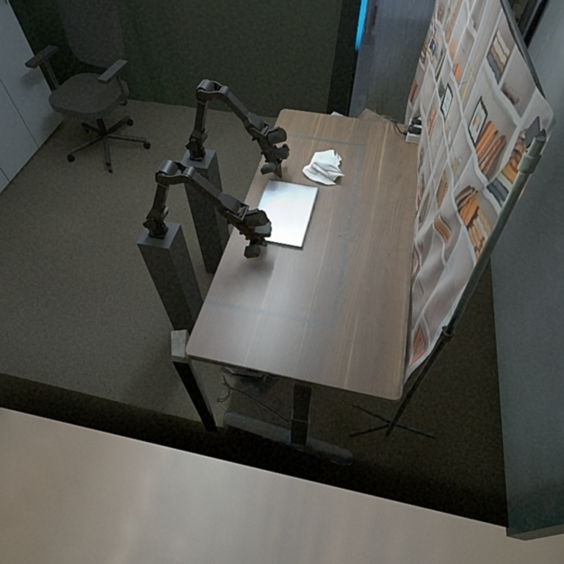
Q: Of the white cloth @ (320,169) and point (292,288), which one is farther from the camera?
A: the white cloth @ (320,169)
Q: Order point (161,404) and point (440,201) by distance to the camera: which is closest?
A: point (440,201)
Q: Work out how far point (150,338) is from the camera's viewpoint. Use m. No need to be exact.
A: 2.5 meters
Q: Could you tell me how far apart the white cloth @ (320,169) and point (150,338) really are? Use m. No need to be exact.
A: 1.4 meters
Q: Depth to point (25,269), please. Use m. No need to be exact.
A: 2.8 meters
